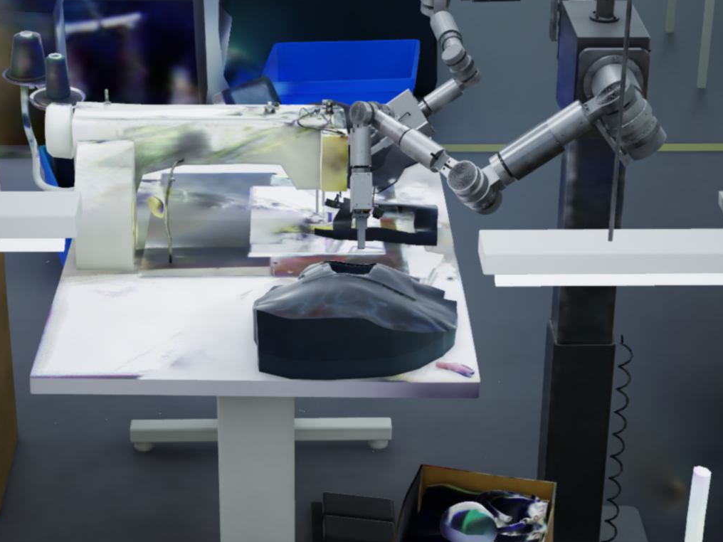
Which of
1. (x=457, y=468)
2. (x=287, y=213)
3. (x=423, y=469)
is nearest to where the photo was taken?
(x=423, y=469)

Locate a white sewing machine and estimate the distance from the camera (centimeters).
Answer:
(107, 156), 447.9 centimeters

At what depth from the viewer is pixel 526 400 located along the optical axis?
5895mm

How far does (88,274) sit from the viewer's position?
4.47m

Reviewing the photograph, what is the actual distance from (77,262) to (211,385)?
639 millimetres

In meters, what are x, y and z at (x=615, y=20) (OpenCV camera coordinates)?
(0.602, -0.594, 4.373)

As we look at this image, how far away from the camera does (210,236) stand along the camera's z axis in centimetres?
466.3

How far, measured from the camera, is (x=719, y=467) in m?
5.56

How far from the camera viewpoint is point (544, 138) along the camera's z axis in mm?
4071

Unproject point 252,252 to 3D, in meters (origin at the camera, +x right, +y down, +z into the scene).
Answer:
(-0.269, -0.047, 4.575)

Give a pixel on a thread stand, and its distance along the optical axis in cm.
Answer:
(77, 95), 497.1 cm

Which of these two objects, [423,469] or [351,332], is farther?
[423,469]

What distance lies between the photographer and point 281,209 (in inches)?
189.15

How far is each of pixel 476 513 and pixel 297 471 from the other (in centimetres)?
140.5

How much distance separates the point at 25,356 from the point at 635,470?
6.696 ft

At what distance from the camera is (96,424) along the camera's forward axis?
573.1 centimetres

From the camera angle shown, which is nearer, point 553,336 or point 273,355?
point 273,355

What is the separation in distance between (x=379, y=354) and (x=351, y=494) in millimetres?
1374

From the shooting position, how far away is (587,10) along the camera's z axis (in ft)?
14.61
